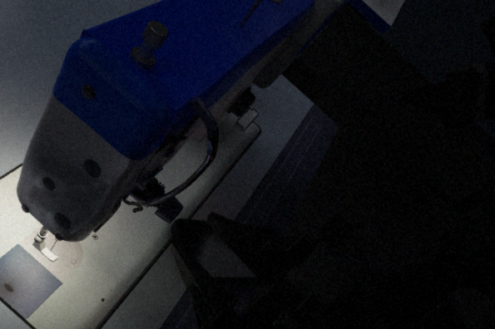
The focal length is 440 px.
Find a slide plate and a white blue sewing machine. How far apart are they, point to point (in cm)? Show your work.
Slide plate: pixel (7, 279), depth ≈ 38.9 cm
White blue sewing machine: pixel (146, 120), depth ≈ 25.1 cm
Difference in the image plane ≈ 17.9 cm
Depth difference = 38.9 − 25.1 = 13.8 cm
Straight-line distance = √(difference in the image plane² + depth difference²) = √(17.9² + 13.8²) = 22.6 cm
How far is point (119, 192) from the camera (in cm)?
30.2
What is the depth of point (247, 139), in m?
0.697
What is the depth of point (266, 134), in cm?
73.3
